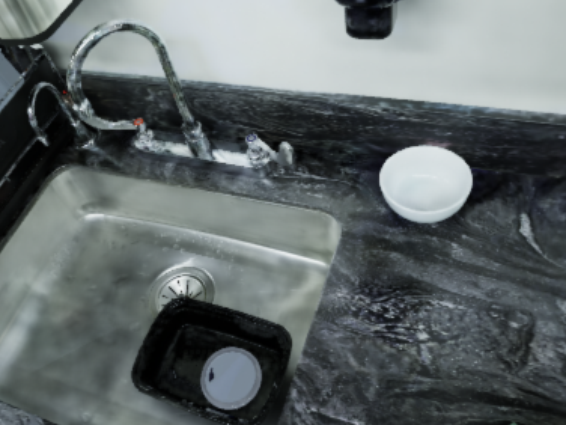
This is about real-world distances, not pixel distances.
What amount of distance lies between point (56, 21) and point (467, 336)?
24.12 inches

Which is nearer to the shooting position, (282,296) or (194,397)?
(194,397)

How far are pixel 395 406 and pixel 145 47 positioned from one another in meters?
0.63

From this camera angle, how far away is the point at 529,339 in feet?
2.23

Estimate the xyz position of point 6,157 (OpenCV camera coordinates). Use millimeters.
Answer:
(-446, -89, 873)

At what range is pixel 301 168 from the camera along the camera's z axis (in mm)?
888

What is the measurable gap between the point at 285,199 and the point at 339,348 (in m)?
0.25

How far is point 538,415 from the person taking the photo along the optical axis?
2.076 ft

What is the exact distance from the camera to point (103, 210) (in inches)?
41.90

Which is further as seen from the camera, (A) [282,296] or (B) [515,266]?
(A) [282,296]

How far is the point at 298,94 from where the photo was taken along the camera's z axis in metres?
0.84

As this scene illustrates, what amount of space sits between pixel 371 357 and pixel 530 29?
418 millimetres

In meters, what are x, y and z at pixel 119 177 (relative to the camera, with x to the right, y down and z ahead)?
(-0.285, -0.062, 0.961)

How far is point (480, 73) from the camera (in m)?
0.73

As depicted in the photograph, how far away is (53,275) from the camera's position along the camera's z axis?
1.00m

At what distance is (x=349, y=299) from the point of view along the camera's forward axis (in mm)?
742
